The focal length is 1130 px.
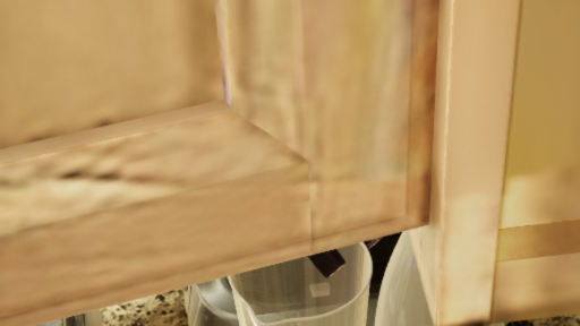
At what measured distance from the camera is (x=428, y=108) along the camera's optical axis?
0.303m

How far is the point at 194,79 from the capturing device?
0.282m

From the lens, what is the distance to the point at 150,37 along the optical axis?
0.271m

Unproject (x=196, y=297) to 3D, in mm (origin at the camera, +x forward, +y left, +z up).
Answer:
(911, 75, -108)

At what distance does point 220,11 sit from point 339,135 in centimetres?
4.9

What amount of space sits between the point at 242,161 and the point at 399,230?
6.0 centimetres

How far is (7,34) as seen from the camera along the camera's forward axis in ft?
0.848

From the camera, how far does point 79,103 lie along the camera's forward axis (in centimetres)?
27.6

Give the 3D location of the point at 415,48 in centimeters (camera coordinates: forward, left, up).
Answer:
(28.7, -3.2, 2.9)

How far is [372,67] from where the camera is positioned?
28.5 centimetres

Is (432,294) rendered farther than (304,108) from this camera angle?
Yes

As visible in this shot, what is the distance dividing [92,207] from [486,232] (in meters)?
0.110

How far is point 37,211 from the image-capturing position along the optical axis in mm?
283

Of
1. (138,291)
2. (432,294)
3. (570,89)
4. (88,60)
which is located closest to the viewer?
(88,60)

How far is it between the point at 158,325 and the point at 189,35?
73.1cm

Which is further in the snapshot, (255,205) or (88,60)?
(255,205)

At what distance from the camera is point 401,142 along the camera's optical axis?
11.99 inches

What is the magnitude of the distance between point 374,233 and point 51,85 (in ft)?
0.347

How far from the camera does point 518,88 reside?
0.288 m

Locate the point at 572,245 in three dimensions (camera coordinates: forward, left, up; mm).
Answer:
(325, -81, -24)

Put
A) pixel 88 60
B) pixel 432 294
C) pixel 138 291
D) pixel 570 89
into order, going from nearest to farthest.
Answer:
pixel 88 60 → pixel 570 89 → pixel 138 291 → pixel 432 294

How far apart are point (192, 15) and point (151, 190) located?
48 mm
